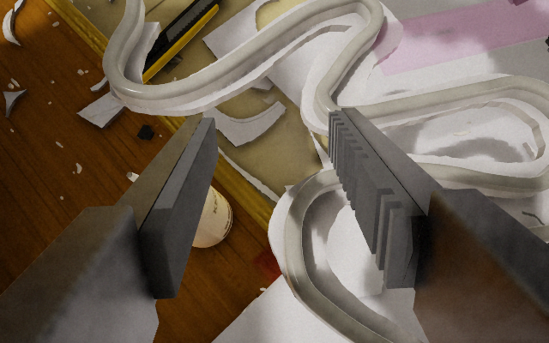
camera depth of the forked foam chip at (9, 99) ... 39.0 cm
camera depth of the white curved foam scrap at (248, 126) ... 35.9 cm
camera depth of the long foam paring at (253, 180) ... 34.2 cm
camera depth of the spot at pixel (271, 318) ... 30.2 cm
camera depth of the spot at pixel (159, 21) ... 41.3 cm
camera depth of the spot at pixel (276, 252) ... 13.1 cm
